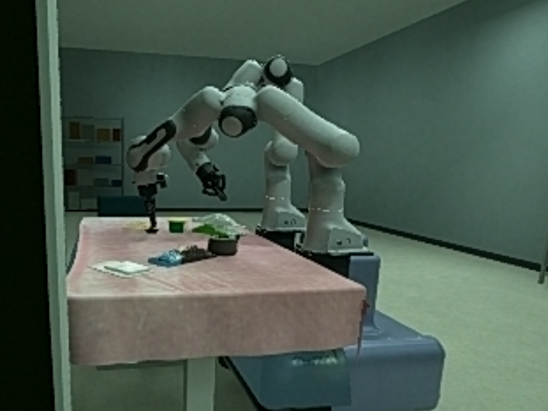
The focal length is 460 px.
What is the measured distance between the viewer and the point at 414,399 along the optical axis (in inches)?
68.95

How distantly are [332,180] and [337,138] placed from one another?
15.3 centimetres

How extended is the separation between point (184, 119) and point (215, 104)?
12.2 cm

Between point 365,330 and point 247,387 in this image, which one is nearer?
point 247,387

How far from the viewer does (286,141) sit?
6.379 ft

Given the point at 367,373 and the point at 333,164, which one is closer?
the point at 333,164

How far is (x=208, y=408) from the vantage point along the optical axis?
122.4 centimetres

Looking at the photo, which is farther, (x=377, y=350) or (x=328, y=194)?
(x=377, y=350)

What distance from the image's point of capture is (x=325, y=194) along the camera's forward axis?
5.072 ft

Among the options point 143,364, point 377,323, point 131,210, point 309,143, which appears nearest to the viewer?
point 309,143

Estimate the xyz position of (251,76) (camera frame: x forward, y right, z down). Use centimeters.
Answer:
(197.2, -9.9, -52.6)

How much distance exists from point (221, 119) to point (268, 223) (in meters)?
0.680

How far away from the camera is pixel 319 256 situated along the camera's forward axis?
153.9 centimetres

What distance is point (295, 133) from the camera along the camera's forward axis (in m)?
1.501

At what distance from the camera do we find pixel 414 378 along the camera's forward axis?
173.9 cm

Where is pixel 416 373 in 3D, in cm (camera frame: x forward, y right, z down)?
(173.8, 52.3, 61.7)

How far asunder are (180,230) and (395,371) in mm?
970

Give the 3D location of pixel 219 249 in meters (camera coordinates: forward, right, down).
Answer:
(1.408, -0.166, 0.134)

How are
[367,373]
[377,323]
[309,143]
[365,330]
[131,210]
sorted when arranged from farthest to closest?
1. [131,210]
2. [377,323]
3. [365,330]
4. [367,373]
5. [309,143]

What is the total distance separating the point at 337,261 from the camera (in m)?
1.561

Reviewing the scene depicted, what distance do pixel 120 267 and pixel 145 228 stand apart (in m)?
0.733

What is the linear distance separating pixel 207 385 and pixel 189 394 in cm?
5.5

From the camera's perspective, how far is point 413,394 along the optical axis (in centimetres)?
174.5
